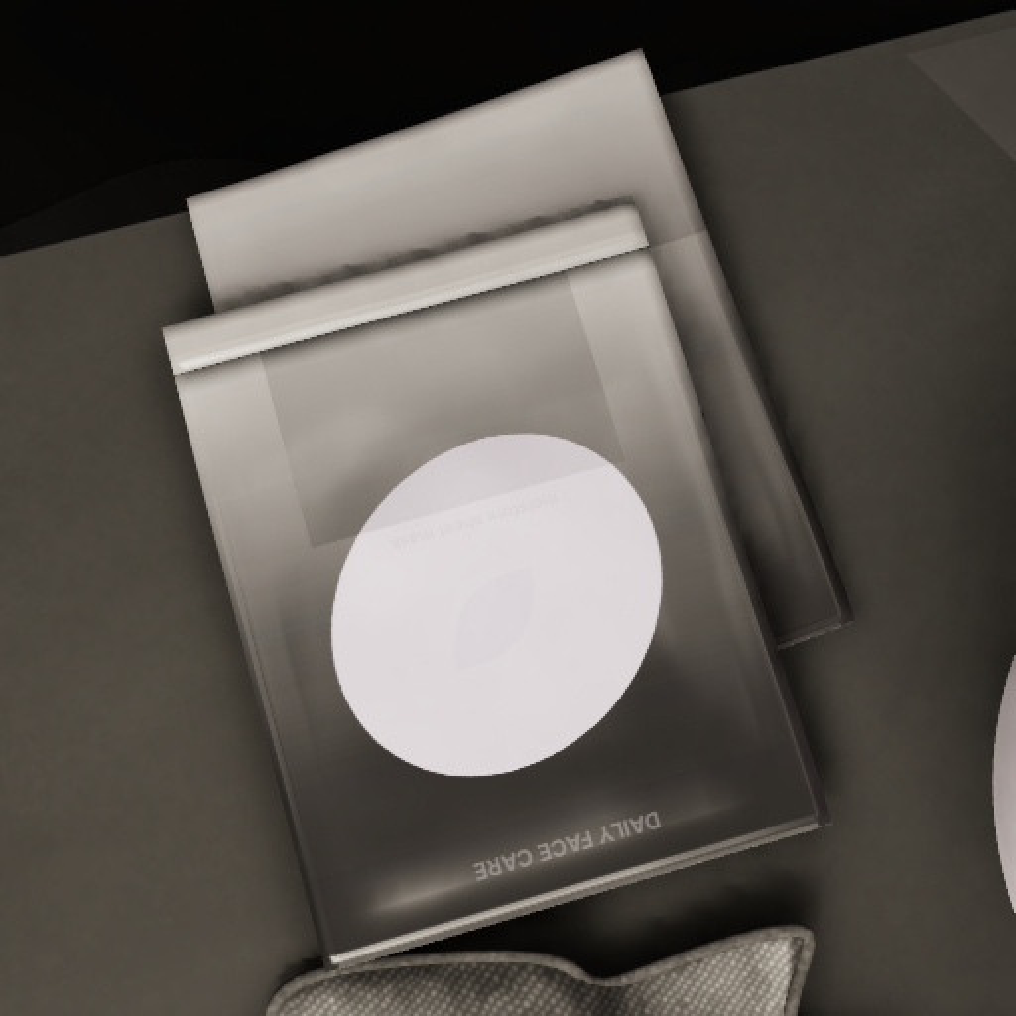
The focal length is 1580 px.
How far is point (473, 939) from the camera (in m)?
0.389
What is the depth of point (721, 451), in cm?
40.7
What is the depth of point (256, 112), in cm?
107.9
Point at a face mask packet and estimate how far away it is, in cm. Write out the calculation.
Pixel: (403, 487)
Edge pixels: (407, 311), (579, 898)
Size in the image = sqrt((579 - 407)**2 + (898 - 311)**2) = 612 px
Physical size ~ 15.3 cm
Distance from the camera = focal length * physical size / size in the image = 1580 * 15.3 / 612 = 39.5 cm
